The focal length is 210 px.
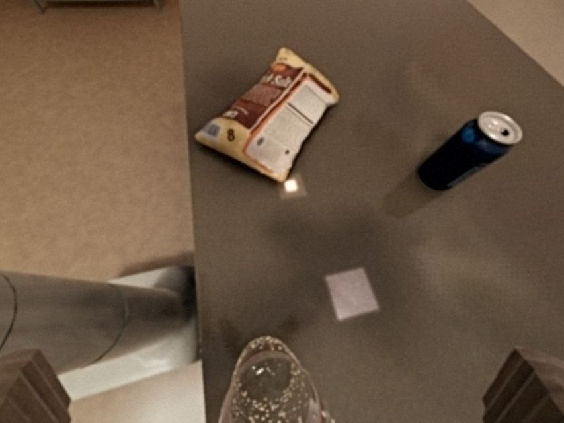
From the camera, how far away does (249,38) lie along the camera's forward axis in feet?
1.760

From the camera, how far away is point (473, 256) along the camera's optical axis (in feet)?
1.131

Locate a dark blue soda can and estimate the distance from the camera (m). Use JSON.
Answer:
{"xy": [473, 141], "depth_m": 0.298}

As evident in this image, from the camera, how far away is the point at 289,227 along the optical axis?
330mm

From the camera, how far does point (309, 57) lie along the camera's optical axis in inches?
20.81

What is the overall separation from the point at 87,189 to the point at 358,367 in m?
1.569

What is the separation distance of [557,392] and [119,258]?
136.1 cm

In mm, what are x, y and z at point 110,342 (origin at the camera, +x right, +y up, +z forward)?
(-320, -244, 383)

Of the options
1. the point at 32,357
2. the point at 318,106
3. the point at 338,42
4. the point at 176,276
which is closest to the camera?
the point at 32,357

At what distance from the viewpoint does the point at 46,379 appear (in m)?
0.062

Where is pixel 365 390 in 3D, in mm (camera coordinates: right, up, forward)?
(96, -209, 254)

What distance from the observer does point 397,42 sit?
23.63 inches

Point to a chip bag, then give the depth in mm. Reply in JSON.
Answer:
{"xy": [288, 112], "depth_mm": 374}

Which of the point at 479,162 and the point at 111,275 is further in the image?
the point at 111,275

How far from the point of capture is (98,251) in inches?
41.57

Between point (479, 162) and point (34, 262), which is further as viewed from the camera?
point (34, 262)

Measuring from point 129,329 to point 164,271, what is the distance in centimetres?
41.0

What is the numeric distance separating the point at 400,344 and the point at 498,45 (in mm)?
892

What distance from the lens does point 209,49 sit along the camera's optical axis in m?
0.500
